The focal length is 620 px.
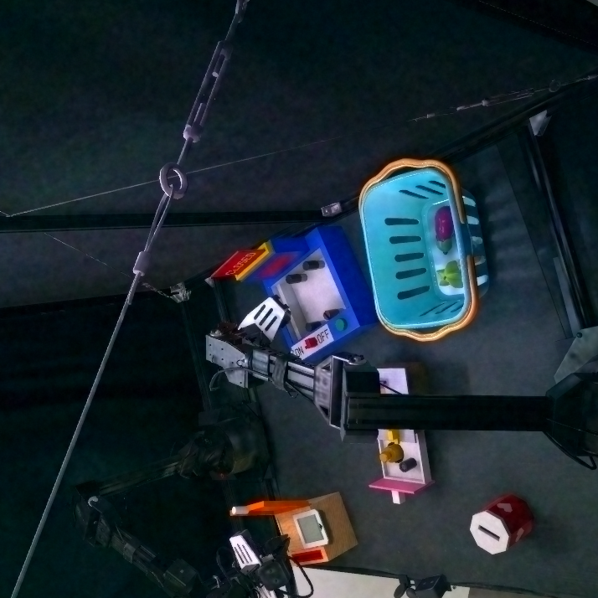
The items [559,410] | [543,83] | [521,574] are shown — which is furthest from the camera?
[521,574]

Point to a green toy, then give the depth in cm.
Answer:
(451, 270), 105.8 cm

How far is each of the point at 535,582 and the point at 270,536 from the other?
0.702 meters

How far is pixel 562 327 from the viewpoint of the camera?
0.956 m

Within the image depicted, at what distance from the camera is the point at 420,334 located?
0.995 metres

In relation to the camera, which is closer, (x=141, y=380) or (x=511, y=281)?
(x=511, y=281)

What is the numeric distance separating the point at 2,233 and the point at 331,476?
0.859 m

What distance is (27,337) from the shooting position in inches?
55.30

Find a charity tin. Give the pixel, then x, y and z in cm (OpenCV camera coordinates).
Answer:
(506, 520), at (32.7, 34.9, 98.0)

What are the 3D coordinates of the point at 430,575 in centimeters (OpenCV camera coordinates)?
(25.2, 53.2, 119.5)

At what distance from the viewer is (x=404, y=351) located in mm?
1180

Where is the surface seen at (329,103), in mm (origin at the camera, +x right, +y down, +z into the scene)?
(36, -232, 734)

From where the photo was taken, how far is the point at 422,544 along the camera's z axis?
3.938 feet

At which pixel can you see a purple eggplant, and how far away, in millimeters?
[446, 231], 1050 millimeters

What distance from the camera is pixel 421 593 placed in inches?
45.36

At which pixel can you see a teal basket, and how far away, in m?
(377, 234), 1.059 m

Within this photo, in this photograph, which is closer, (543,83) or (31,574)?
(543,83)

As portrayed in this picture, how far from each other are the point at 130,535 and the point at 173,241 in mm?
573

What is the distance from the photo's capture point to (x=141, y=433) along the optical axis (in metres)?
1.562

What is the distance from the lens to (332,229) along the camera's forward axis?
123.5 cm

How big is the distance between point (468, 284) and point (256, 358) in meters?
0.337
